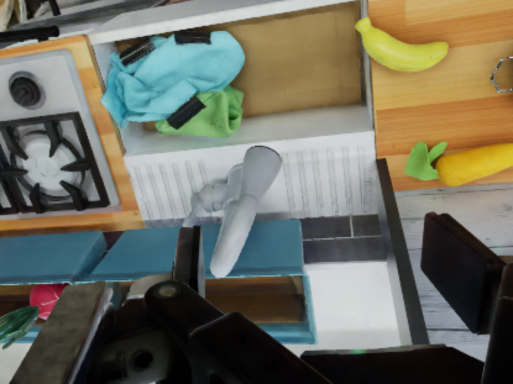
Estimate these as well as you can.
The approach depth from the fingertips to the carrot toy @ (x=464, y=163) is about 13.8 in.
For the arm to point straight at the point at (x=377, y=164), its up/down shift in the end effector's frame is 3.9 in down.
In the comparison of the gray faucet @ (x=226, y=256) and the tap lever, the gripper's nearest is the gray faucet.
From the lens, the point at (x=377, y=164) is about 22.5 in away.
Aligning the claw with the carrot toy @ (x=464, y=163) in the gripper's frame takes 9.7 in to the right and 3.4 in down.
